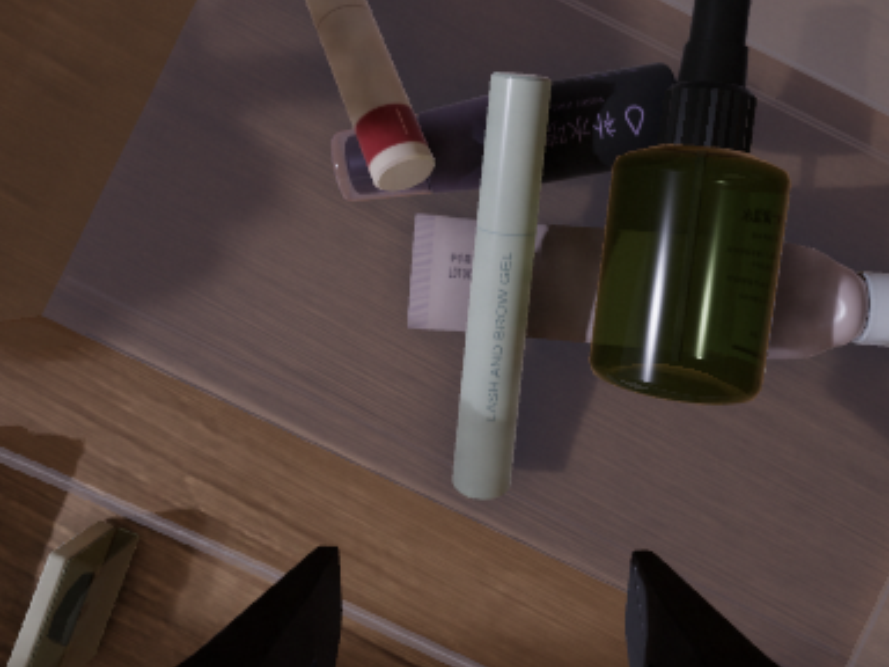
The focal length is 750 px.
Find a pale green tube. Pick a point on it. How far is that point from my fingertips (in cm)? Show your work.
Where the fingertips would meet: pixel (485, 583), depth ~ 10.9 cm
Pale green tube: pixel (512, 172), depth ~ 17.7 cm
Forward = object depth - fingertip depth = 17.7 - 10.9 = 6.8 cm
Right of the fingertips ~ 0.5 cm
Down from the fingertips ~ -6.8 cm
Straight-line distance = sqrt(forward**2 + right**2 + down**2) = sqrt(6.8**2 + 0.5**2 + (-6.8)**2) = 9.6 cm
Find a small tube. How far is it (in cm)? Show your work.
Pixel: (346, 15)
Edges: (324, 52), (379, 30)
Apparent size = sqrt((379 - 324)**2 + (52 - 30)**2) = 59 px
Actual size ~ 1.5 cm
Depth = focal length * actual size / apparent size = 750 * 1.5 / 59 = 19.1 cm
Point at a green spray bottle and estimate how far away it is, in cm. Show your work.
Pixel: (718, 221)
Edges: (673, 400), (705, 146)
Apparent size = sqrt((705 - 673)**2 + (400 - 146)**2) = 256 px
Actual size ~ 5.7 cm
Depth = focal length * actual size / apparent size = 750 * 5.7 / 256 = 16.7 cm
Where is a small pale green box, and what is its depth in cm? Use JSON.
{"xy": [77, 624], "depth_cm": 19.4}
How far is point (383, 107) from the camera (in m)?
0.179
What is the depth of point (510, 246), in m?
0.182
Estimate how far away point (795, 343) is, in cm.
20.4
